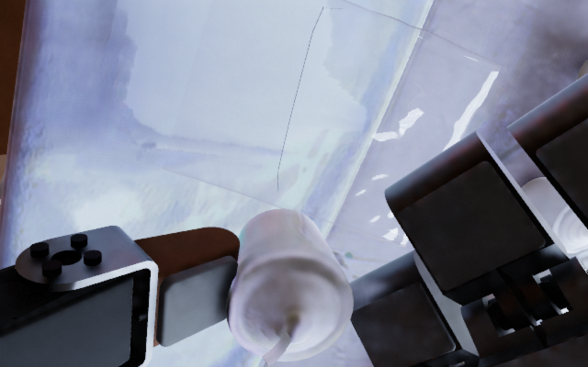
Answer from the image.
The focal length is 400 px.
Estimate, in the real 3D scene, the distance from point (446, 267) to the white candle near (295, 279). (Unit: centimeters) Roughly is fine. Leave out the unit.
4
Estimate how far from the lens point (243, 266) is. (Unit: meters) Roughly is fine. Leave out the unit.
0.12
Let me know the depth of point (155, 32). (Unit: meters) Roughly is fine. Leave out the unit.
0.19
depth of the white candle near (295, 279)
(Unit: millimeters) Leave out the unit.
113
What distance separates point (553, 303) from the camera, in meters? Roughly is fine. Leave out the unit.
0.10
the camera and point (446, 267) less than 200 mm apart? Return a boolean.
true
